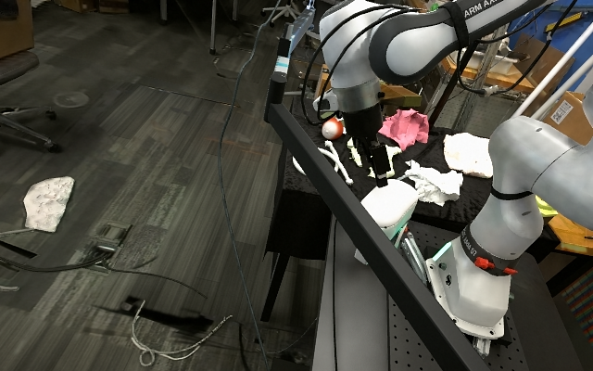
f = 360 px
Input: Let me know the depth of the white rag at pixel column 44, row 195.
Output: 1.88 meters
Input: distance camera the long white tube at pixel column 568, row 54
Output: 1.89 meters
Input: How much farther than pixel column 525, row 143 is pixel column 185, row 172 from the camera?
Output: 1.65 meters
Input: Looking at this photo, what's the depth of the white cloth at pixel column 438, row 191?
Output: 1.16 meters
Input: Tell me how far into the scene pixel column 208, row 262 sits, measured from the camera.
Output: 1.83 meters
